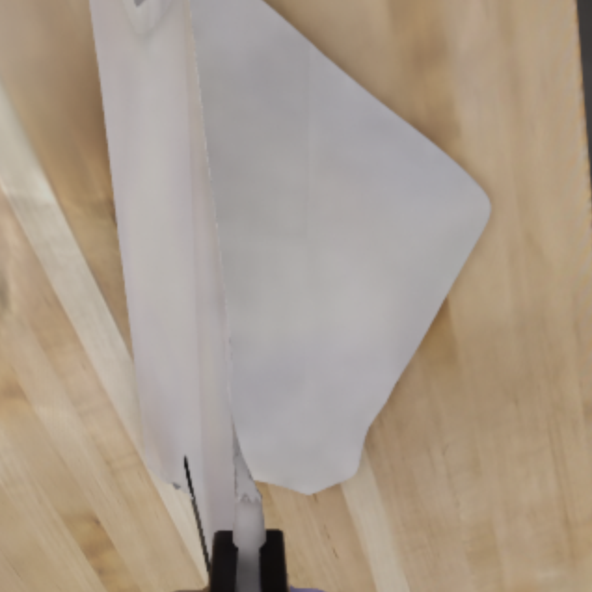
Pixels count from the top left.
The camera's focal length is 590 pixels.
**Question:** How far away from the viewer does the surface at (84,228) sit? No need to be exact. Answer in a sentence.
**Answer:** The surface at (84,228) has a depth from the camera of 36 cm.

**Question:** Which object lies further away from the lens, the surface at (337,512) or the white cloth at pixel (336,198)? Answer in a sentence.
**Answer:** From the camera's viewpoint, the farther of the surface at (337,512) and the white cloth at pixel (336,198) is the surface at (337,512).

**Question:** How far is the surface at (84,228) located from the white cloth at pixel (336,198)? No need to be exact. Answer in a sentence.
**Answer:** The real-world distance between the surface at (84,228) and the white cloth at pixel (336,198) is approximately 15 cm.

